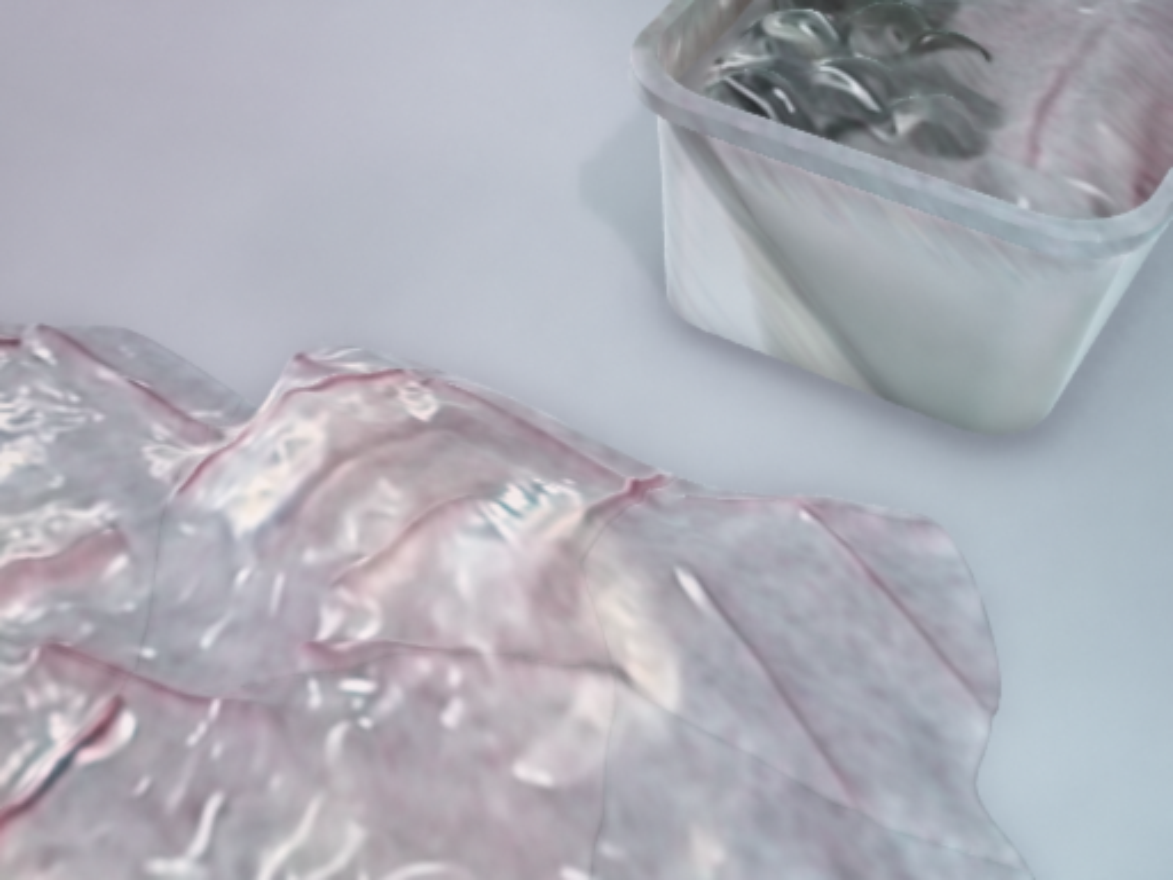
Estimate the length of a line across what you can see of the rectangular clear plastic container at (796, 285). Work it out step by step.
Actual span ≈ 11.0 cm
Edge pixels: (660, 138), (1108, 317)
Span in the image = √((1108 - 660)² + (317 - 138)²) = 482 px
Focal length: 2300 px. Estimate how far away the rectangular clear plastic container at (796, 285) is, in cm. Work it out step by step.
Distance = focal length × actual span / span in the image = 2300 × 11.0 / 482 = 52.5 cm
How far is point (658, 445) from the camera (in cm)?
54.6
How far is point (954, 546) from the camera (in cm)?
52.3
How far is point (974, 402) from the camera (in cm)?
53.9
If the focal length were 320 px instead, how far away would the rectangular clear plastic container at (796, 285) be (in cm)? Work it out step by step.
Distance = focal length × actual span / span in the image = 320 × 11.0 / 482 = 7.3 cm
